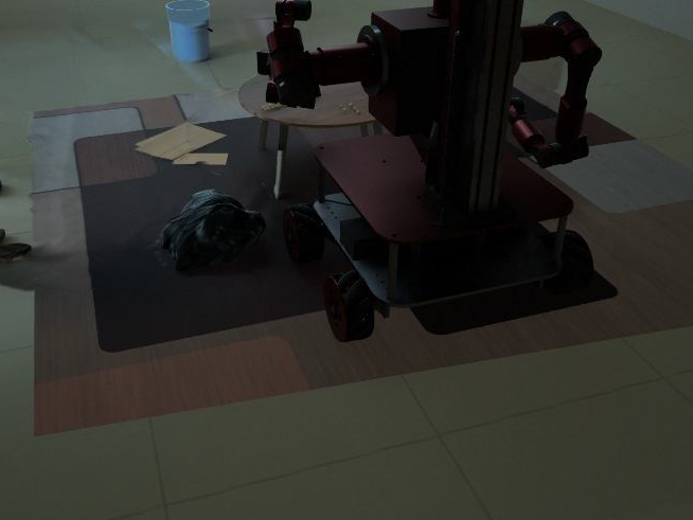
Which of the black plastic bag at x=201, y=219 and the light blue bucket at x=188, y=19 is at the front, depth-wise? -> the black plastic bag
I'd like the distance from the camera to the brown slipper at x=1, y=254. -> 224 centimeters
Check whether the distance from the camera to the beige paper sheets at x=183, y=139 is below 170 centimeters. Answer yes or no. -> no
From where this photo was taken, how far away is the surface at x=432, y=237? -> 175 centimeters
